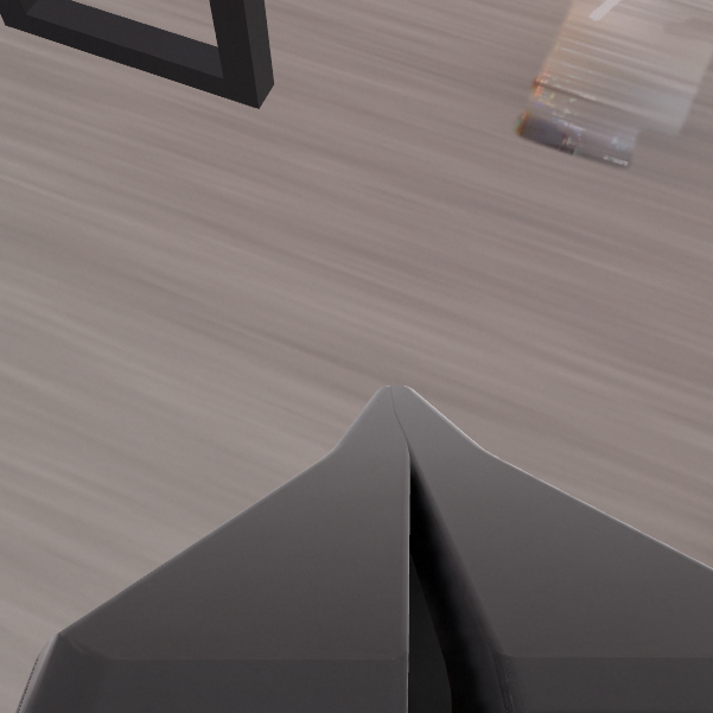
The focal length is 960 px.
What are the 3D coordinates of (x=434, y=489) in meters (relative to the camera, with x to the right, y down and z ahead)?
(0.006, 0.011, 0.076)

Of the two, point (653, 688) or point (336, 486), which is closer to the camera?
point (653, 688)

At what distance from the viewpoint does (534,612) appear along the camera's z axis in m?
0.053

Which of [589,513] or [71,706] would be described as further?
[589,513]

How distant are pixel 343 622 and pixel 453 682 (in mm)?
16

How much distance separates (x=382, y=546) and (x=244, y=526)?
10 millimetres

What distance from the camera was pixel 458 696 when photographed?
0.206ft

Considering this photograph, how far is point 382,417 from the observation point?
103 millimetres

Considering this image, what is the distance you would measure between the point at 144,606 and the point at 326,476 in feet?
0.091

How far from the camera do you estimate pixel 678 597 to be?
0.182 ft

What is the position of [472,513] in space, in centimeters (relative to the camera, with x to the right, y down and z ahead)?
(0.8, 1.1, 7.1)

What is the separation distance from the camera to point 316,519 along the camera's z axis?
69mm

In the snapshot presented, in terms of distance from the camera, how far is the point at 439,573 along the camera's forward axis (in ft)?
0.227

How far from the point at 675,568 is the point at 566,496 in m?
0.015

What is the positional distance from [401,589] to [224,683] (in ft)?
0.045

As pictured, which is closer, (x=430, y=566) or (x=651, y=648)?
(x=651, y=648)

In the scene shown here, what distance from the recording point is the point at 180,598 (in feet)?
0.182

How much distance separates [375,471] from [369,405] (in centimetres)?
2.8

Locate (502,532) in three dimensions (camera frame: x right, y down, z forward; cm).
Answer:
(1.0, 1.2, 6.7)

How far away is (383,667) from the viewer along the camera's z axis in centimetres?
4.8

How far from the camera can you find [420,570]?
8.1 centimetres
